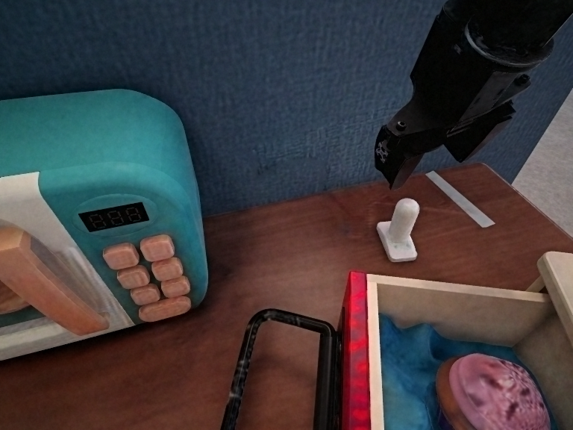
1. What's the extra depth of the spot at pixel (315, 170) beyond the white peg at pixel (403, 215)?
71 millimeters.
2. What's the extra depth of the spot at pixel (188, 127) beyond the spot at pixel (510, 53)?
127 millimeters.
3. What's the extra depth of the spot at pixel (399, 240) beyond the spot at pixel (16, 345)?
74 millimeters.
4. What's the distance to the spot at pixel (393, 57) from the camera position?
284 millimeters.
